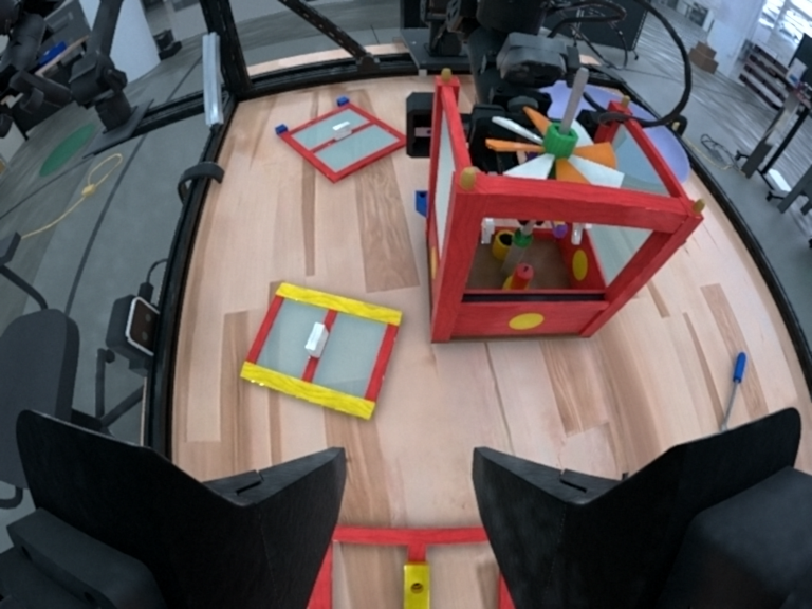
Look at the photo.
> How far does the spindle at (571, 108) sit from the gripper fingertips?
18.4 centimeters.
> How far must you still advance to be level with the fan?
8.0 centimeters.
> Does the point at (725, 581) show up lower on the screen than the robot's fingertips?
Yes.
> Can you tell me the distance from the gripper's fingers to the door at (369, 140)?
39.6 centimeters.
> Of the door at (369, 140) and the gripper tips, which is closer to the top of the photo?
The door at (369, 140).
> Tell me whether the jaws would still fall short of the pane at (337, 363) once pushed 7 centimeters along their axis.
Yes.
